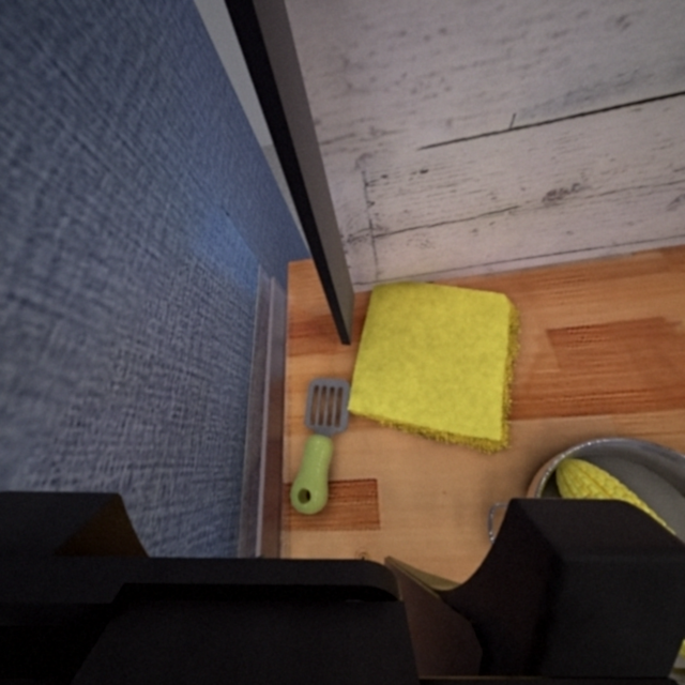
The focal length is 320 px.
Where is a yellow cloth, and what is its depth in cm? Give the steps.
Pixel: (404, 350)
Endpoints: (357, 354), (512, 376)
Size in the image = sqrt((512 - 357)^2 + (376 - 354)^2) = 157 px
Physical size: about 10.7 cm
Depth = focal length * physical size / size in the image = 320 * 10.7 / 157 = 21.8 cm
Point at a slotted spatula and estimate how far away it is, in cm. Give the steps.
Pixel: (309, 467)
Endpoints: (309, 513), (332, 379)
Size in the image = sqrt((332 - 309)^2 + (513 - 379)^2) = 136 px
Physical size: about 8.8 cm
Depth = focal length * physical size / size in the image = 320 * 8.8 / 136 = 20.7 cm
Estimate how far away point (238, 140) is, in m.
0.28
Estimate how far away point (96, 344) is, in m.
0.12
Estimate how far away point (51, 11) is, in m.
0.12
